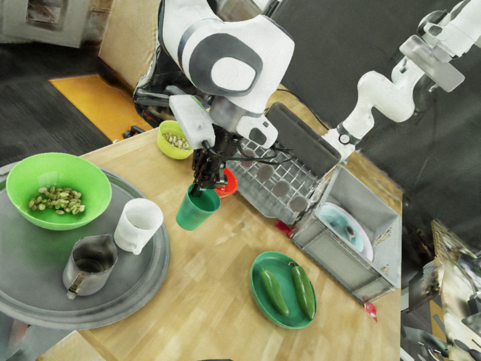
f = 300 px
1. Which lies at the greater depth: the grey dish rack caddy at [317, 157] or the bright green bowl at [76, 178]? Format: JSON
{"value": "grey dish rack caddy"}
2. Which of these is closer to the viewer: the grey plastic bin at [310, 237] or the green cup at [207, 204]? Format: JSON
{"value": "green cup"}
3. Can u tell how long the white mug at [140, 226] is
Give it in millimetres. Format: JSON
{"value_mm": 104}
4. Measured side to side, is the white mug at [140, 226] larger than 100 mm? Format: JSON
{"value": false}
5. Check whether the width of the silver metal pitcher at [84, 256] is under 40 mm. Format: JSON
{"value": false}
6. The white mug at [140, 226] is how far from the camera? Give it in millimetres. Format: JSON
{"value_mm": 623}
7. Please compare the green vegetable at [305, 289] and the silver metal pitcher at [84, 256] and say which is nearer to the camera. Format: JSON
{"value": "silver metal pitcher"}
